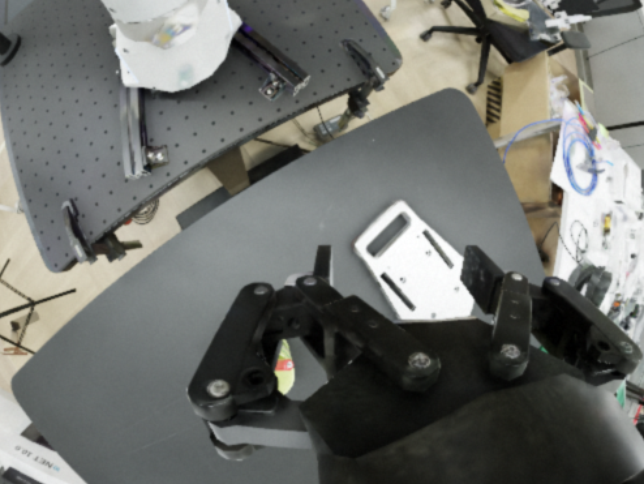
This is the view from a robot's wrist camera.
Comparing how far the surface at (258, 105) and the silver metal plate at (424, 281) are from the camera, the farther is the silver metal plate at (424, 281).
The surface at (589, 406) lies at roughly 29 mm from the camera.
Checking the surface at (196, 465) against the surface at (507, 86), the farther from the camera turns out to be the surface at (507, 86).
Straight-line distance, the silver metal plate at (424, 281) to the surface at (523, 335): 486 mm.
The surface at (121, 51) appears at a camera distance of 255 mm.
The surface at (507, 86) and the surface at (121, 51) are 1560 mm apart.
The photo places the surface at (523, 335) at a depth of 69 mm.
